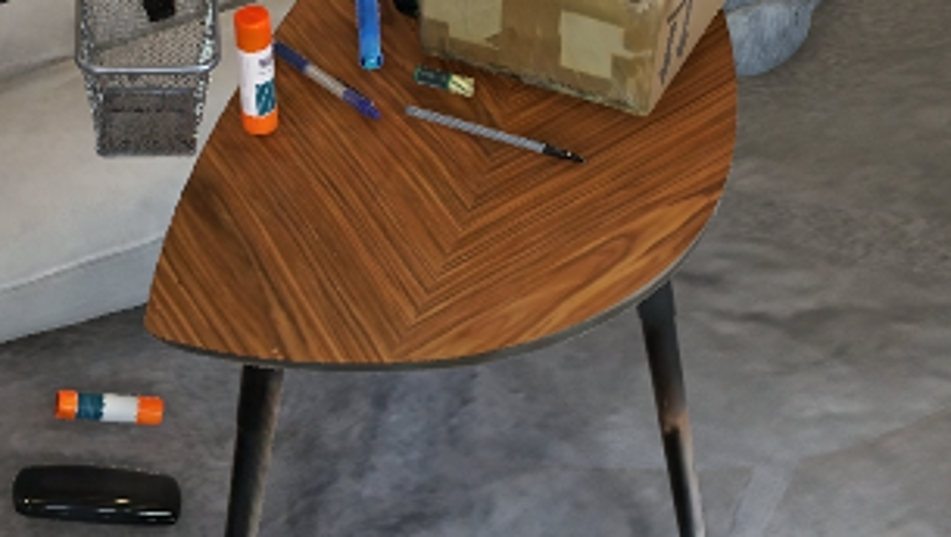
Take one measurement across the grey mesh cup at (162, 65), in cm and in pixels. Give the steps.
Actual size ≈ 9.6 cm
Endpoints: (75, 65), (218, 65)
Size in the image = 218 - 75 = 143 px
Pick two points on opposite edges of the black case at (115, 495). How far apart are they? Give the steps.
Actual size ≈ 16.0 cm
Endpoints: (12, 488), (183, 501)
Size in the image = √((183 - 12)² + (501 - 488)²) = 171 px
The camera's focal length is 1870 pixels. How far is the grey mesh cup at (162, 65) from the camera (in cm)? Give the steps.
Distance = focal length × actual size / size in the image = 1870 × 9.6 / 143 = 125.5 cm
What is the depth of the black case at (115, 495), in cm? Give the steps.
Distance = focal length × actual size / size in the image = 1870 × 16.0 / 171 = 175.0 cm
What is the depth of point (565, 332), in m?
1.280
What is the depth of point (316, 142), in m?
1.436
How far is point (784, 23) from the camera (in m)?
2.204
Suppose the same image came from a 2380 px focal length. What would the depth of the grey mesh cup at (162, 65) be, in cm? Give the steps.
Distance = focal length × actual size / size in the image = 2380 × 9.6 / 143 = 159.8 cm
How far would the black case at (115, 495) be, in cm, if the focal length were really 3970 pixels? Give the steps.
Distance = focal length × actual size / size in the image = 3970 × 16.0 / 171 = 371.5 cm
